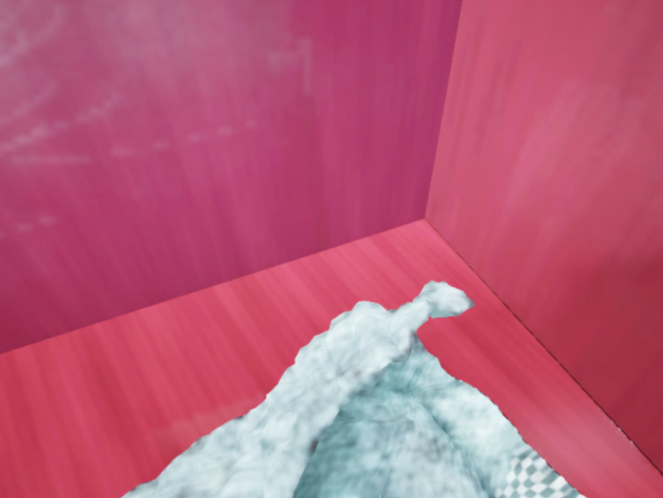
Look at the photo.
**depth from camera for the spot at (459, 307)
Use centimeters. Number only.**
11

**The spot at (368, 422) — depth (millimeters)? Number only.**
122

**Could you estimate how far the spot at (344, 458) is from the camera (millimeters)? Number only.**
116

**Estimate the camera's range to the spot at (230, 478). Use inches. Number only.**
3

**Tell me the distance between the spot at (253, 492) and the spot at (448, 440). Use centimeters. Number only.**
6

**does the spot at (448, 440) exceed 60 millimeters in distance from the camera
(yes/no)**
Yes

